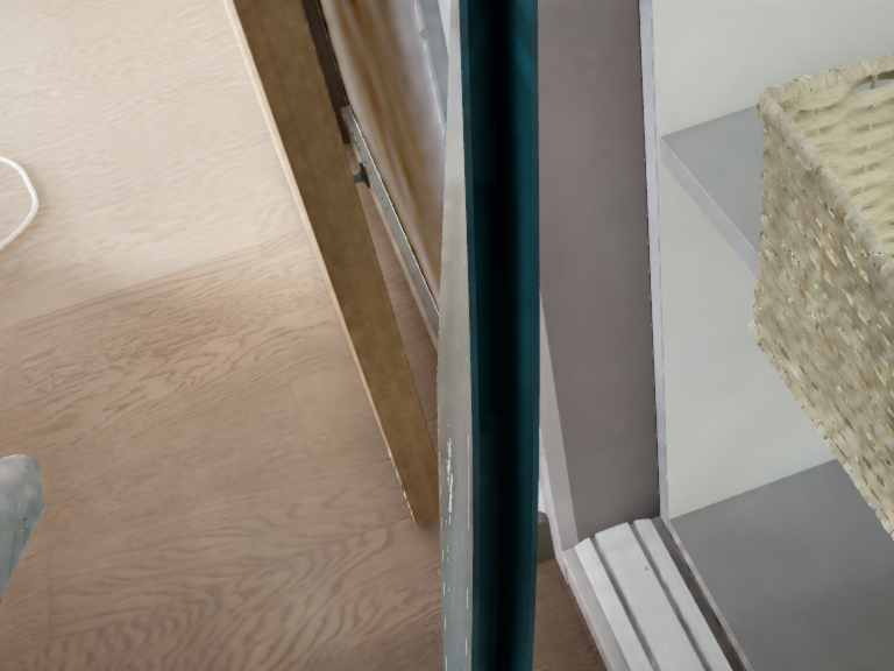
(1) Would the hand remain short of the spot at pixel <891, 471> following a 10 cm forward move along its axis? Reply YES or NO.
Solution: YES
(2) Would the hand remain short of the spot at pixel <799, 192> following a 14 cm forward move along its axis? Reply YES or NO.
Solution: YES
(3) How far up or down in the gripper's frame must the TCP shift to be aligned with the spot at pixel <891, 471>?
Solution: 12.9 cm down
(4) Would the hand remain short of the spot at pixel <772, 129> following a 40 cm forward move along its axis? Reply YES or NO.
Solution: NO
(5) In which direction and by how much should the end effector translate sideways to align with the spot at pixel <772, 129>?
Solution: 12.9 cm to the right
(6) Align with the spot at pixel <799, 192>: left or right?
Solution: Right
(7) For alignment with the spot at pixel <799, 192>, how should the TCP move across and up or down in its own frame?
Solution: 13.7 cm to the right / 2.3 cm down
